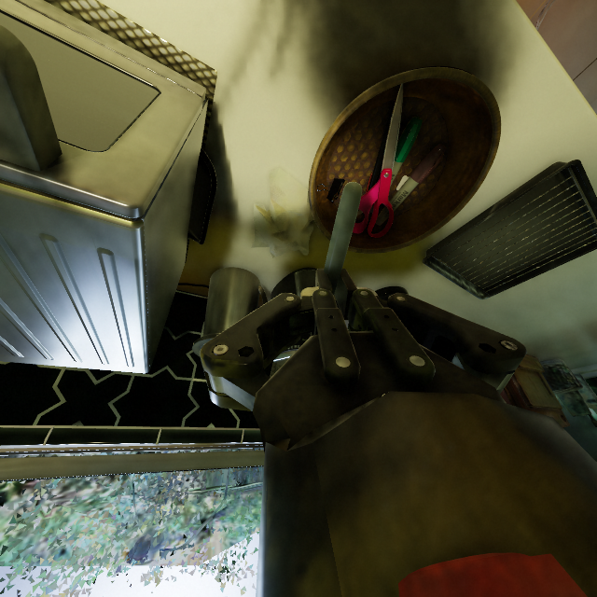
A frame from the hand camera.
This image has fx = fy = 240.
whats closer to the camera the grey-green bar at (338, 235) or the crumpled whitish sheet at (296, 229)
The grey-green bar is nearer.

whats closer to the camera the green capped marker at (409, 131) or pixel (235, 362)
Pixel (235, 362) is nearer.

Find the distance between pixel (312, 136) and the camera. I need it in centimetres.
Around 32.8 centimetres.

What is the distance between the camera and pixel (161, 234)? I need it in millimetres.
Around 201 millimetres.

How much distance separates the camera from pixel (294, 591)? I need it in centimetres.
Looks like 3.4 centimetres.

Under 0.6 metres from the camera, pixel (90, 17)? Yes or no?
yes

